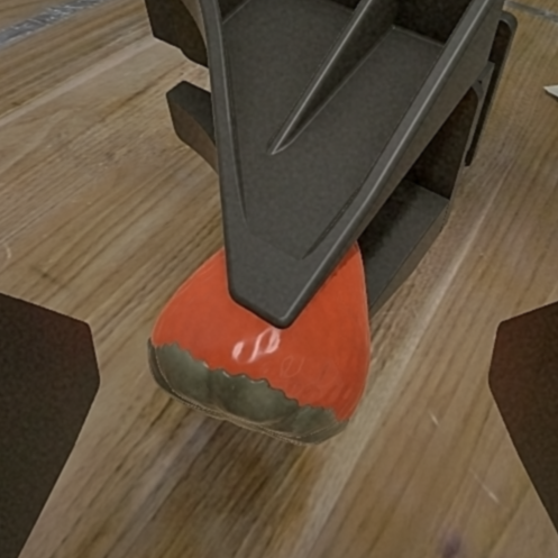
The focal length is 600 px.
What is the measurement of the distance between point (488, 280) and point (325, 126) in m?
0.24

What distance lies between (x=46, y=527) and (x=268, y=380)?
162mm

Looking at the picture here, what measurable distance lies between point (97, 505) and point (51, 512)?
0.02 m

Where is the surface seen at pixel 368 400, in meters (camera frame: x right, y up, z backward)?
(0.040, -0.054, -0.269)

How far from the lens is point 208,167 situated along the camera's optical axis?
1.198ft

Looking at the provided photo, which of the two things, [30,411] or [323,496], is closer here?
[30,411]

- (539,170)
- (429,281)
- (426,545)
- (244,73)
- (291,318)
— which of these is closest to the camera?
(291,318)

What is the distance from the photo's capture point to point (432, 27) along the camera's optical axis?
0.13 metres

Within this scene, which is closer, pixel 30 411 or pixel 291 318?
pixel 30 411

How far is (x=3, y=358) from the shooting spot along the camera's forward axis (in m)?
0.07

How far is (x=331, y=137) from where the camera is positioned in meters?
0.12

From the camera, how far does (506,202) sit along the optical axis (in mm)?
376

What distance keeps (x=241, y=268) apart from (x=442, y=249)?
0.26 m

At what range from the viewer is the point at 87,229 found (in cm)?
31.9

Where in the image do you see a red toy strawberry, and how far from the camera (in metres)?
(222,341), 0.101 metres

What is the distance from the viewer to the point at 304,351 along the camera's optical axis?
10.2 cm

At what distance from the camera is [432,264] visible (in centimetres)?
33.1

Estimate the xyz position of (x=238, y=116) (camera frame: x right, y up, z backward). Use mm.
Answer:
(-8, 34, -122)
